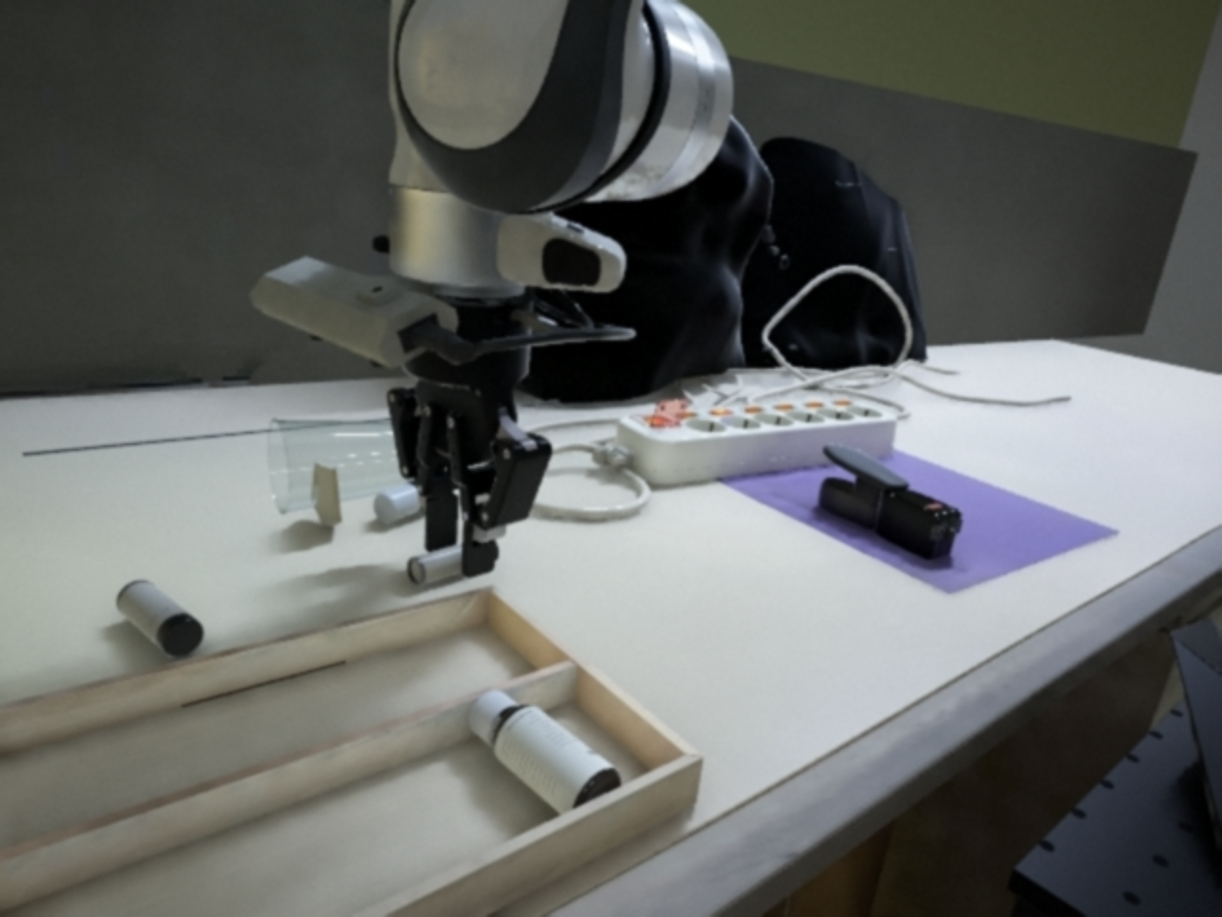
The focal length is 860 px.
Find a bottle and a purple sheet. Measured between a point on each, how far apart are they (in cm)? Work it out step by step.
Bottle: at (560, 776), depth ≈ 34.9 cm
Purple sheet: at (986, 549), depth ≈ 68.9 cm
Difference across the image ≈ 32.5 cm
Depth difference = 68.9 - 34.9 = 34.0 cm
Total distance = √(difference across the image² + depth difference²) = √(32.5² + 34.0²) = 47.0 cm
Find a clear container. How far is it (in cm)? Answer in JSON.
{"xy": [308, 447], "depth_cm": 59.5}
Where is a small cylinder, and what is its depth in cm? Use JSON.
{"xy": [432, 568], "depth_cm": 53.8}
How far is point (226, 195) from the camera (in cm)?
84.3
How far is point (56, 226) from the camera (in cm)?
77.4
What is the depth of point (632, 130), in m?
0.35
